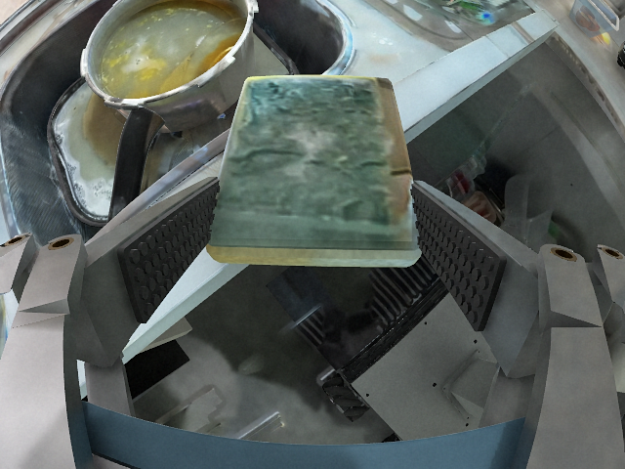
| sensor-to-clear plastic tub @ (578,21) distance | 352 millimeters |
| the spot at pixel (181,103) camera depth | 276 millimeters |
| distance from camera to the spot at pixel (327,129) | 131 millimeters |
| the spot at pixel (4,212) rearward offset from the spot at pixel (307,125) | 65 millimeters |
